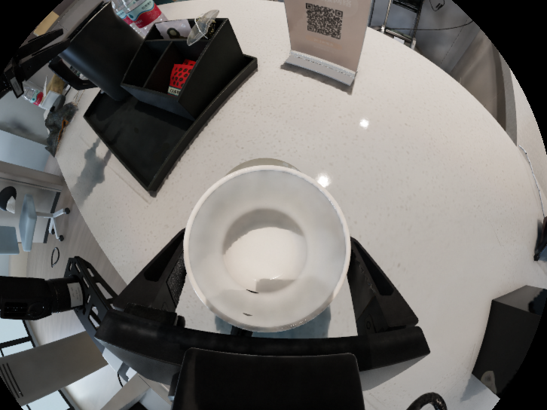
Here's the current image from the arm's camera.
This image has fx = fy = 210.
The sideways correction needed to align the end effector with the black tray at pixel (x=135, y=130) is 8.6 inches left.
The sideways correction needed to align the end effector with the pink sign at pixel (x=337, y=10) is 2.8 inches right.
Along the tool axis, the pink sign sits beyond the tool tip by 5.0 inches.
Only counting the approach direction, the black tray is forward of the fingertip plane by 8.0 inches.
